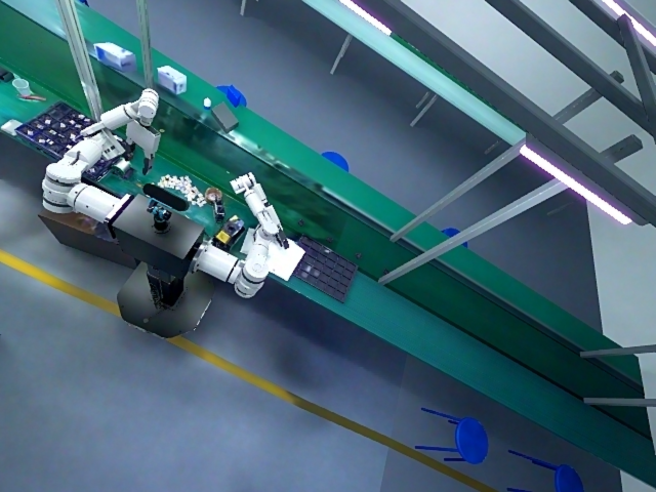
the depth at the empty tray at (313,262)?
2.10 m

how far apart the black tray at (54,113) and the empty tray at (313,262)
1.69 m

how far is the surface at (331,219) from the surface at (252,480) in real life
1.83 m

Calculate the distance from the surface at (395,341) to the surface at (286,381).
0.93 m

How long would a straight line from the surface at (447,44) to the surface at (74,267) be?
2.59 m

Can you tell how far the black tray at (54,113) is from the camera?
1.79 m

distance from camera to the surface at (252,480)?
2.14 m

